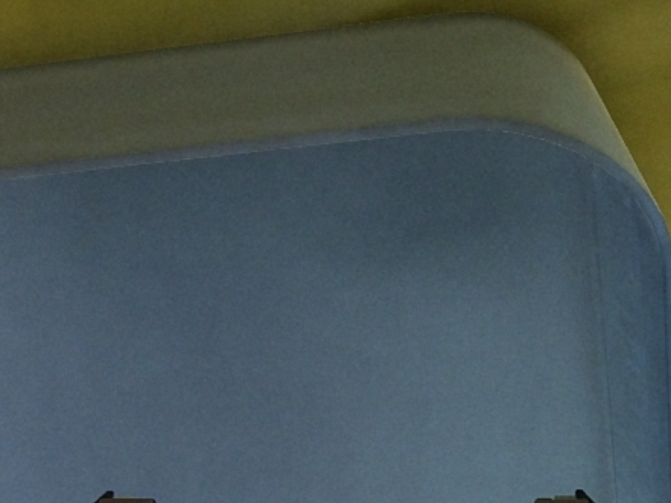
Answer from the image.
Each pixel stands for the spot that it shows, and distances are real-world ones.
est. distance the point at (609, 269) to the point at (257, 366): 68 mm
farther from camera (the point at (396, 406) vs the point at (114, 73)): The point at (396, 406)
the point at (116, 430) distance from lens: 237 mm
spatial distance the point at (394, 388) to the point at (116, 430): 56 mm
the point at (609, 269) depth from viewpoint: 191 mm
estimated depth of the point at (257, 366): 223 mm
depth reading for the point at (522, 411): 224 mm
estimated depth of the point at (394, 388): 223 mm
